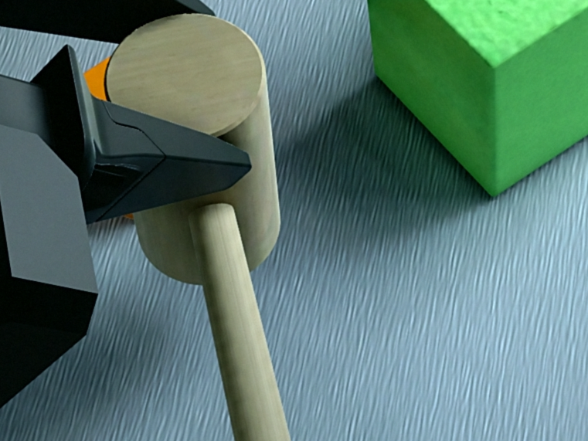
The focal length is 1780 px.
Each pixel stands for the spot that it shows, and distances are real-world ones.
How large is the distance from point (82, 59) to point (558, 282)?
0.166 m

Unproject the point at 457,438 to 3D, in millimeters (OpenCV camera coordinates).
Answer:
(43, 58, 469)

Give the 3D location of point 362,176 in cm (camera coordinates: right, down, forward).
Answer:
(2.0, -1.3, 51.8)

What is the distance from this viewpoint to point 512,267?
49.6 centimetres

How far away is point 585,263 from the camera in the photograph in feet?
1.621

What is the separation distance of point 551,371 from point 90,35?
153mm

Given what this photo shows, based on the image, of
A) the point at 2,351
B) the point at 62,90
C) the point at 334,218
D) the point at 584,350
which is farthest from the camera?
the point at 334,218

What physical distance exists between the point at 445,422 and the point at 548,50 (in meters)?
0.102

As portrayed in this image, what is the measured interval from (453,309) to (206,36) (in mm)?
116

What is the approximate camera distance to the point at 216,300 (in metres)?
0.418

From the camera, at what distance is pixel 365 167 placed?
520 millimetres

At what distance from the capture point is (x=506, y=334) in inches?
19.08

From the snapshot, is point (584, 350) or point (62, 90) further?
point (584, 350)

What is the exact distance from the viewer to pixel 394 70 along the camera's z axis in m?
0.520

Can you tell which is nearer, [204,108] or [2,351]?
[2,351]

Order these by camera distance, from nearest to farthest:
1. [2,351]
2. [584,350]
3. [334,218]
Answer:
[2,351] < [584,350] < [334,218]

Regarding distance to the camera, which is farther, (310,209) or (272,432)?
(310,209)

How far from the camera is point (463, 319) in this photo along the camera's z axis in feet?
1.603

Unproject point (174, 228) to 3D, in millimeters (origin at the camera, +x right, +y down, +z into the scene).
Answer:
(-30, 2, 441)

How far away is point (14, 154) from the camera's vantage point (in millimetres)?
327

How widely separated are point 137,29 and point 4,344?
12.7 cm

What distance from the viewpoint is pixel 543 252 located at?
498 mm

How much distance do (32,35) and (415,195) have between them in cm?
13.6
